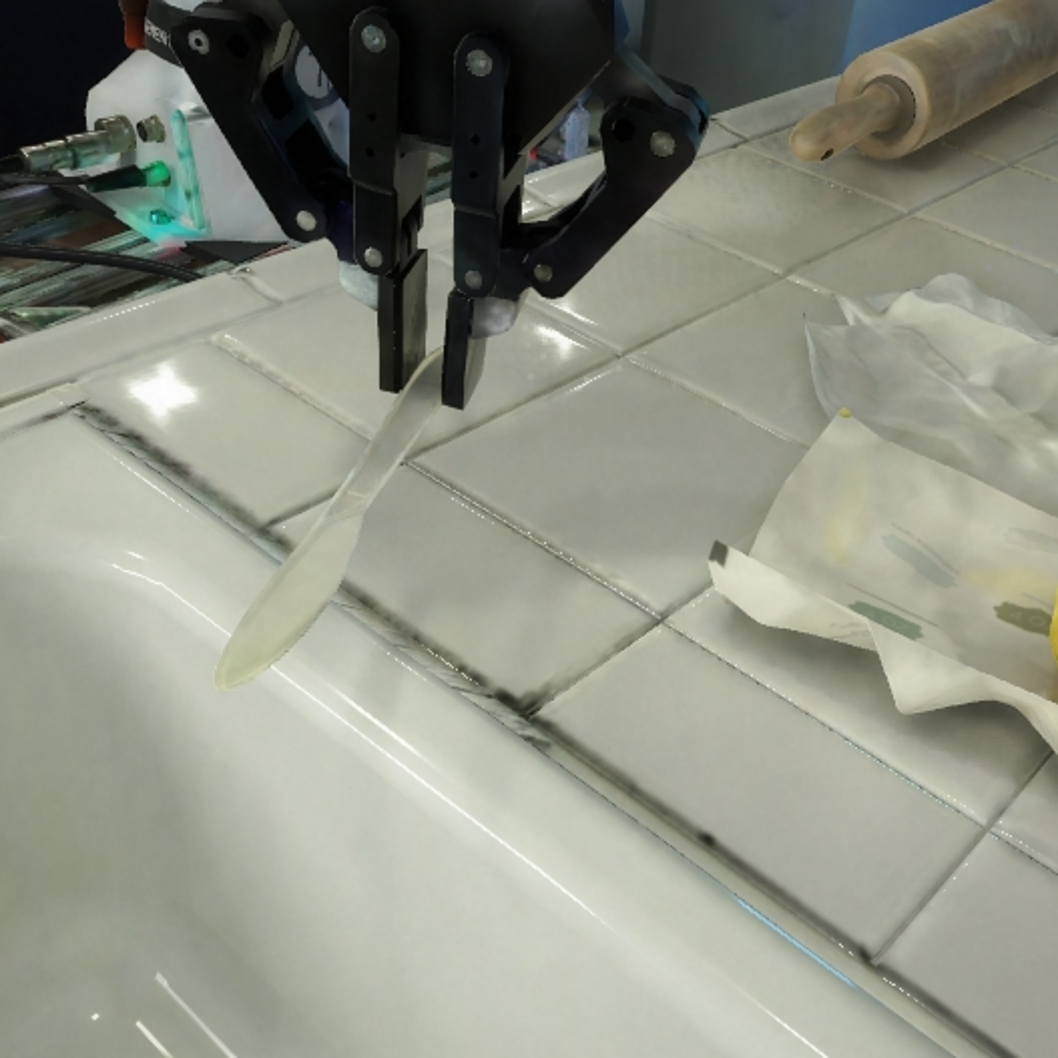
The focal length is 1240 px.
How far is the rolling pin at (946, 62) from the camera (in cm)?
69.4
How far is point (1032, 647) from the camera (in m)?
0.369
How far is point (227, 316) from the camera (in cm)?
47.7
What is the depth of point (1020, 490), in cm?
42.3
